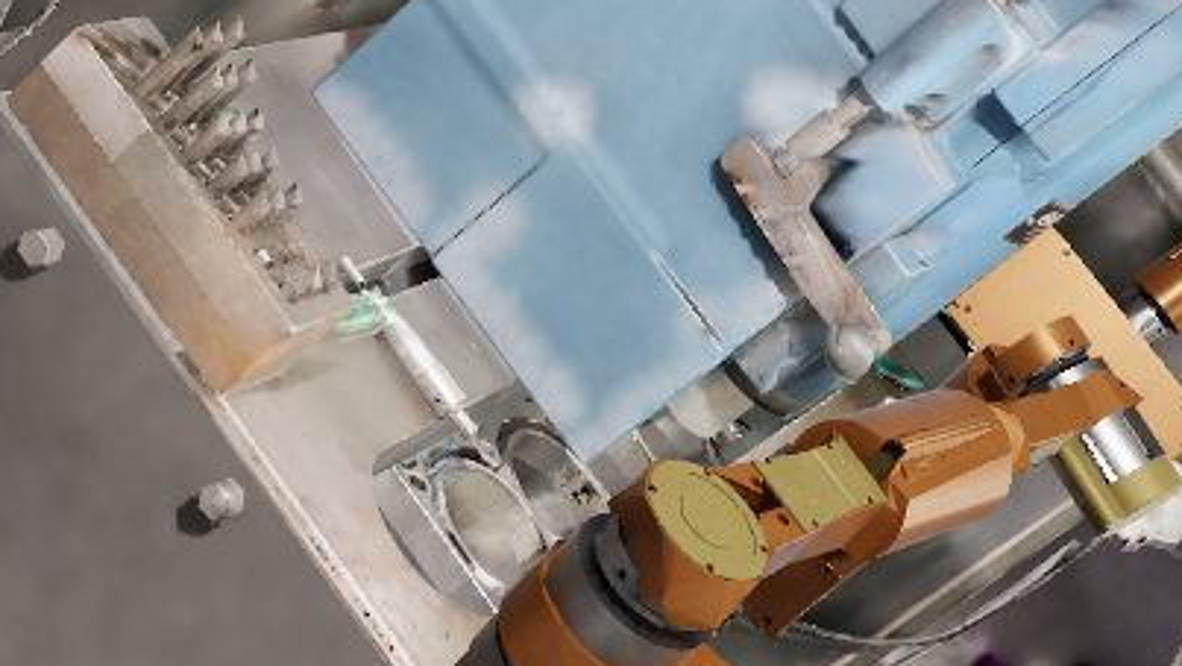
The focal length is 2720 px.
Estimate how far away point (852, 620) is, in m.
2.247
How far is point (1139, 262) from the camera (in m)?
2.108
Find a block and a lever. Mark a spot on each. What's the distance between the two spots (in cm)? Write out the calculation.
Block: pixel (71, 107), depth ≈ 131.0 cm
Lever: pixel (772, 192), depth ≈ 144.6 cm
Difference across the image ≈ 35.4 cm
Depth difference = 144.6 − 131.0 = 13.6 cm
Total distance = √(difference across the image² + depth difference²) = √(35.4² + 13.6²) = 37.9 cm
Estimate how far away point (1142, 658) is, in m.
2.791
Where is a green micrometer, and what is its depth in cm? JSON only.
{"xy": [423, 362], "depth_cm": 143.5}
